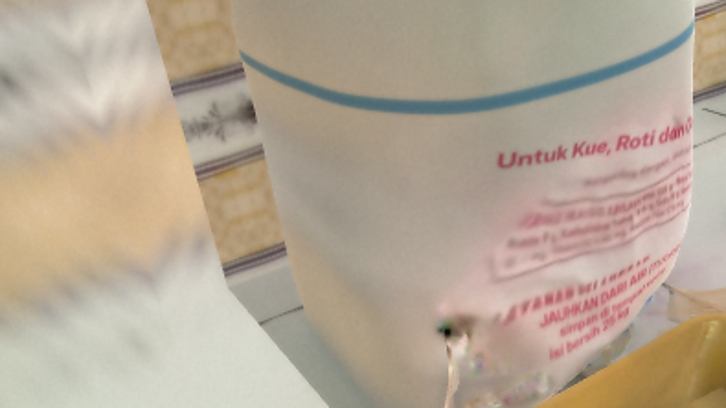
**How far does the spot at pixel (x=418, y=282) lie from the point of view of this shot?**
Maybe 55.4 centimeters.

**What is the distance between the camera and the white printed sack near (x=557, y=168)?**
It's 53.8 centimeters away.

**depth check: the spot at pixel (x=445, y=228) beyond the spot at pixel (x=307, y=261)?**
No.

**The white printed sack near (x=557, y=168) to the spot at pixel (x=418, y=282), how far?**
It's about 10.6 centimeters.

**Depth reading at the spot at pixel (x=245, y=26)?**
That's 63.9 centimeters.

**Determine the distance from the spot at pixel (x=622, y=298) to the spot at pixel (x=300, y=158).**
They're about 22.8 centimeters apart.

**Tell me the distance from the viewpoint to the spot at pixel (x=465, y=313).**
54.9 centimeters from the camera.

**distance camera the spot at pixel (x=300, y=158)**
62.8 centimeters from the camera.

